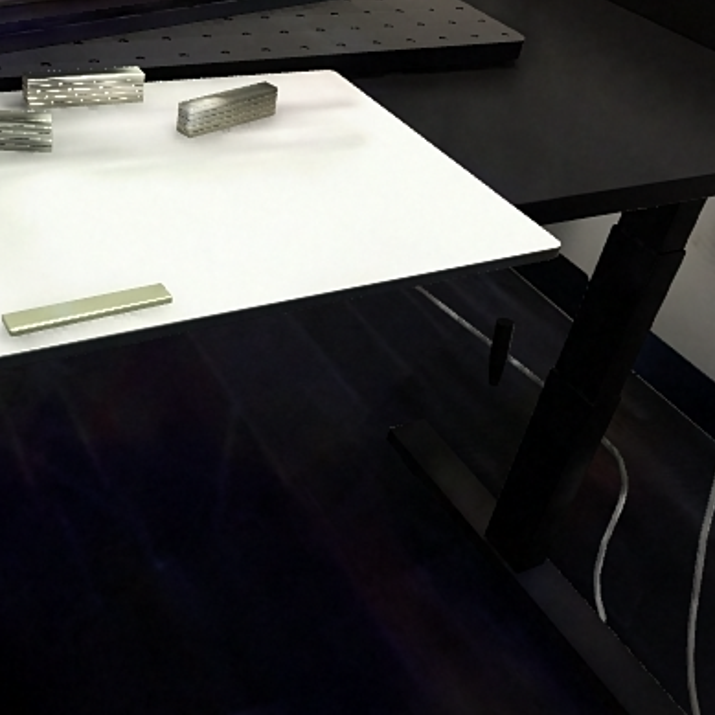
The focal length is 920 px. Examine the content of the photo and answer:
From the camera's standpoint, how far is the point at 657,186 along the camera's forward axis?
501 millimetres

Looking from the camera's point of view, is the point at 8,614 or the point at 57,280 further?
the point at 8,614

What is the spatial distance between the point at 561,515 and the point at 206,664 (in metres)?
0.525

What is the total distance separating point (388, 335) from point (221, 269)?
1.529 m

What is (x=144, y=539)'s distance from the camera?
53.68 inches

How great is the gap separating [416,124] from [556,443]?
78.9cm

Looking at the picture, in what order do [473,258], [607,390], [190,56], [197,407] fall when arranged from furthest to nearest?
[197,407] > [607,390] > [190,56] > [473,258]

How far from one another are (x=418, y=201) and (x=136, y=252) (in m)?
0.138

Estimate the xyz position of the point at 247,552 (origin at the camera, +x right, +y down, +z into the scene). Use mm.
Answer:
(-166, 292, 1380)

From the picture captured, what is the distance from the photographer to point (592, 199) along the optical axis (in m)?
0.479

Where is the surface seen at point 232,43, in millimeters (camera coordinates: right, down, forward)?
(-72, -181, 522)

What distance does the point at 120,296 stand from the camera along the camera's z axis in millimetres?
318

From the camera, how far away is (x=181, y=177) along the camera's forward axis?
1.319 ft

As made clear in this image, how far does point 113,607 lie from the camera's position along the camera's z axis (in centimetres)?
126.3

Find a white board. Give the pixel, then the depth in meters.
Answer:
[324,208], 0.402 meters

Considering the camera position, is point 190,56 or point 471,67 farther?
point 471,67

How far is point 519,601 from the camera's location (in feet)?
4.598

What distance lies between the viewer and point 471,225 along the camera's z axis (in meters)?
0.413
